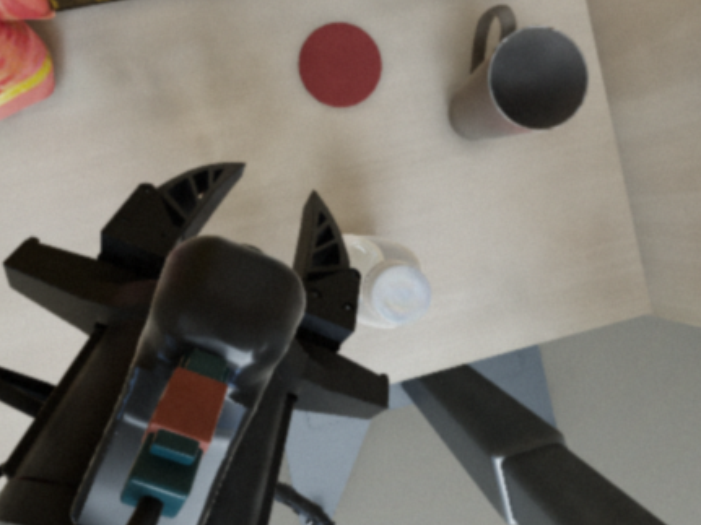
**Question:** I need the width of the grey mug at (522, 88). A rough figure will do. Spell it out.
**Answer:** Four inches.

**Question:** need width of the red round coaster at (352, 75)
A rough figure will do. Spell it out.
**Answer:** Four inches.

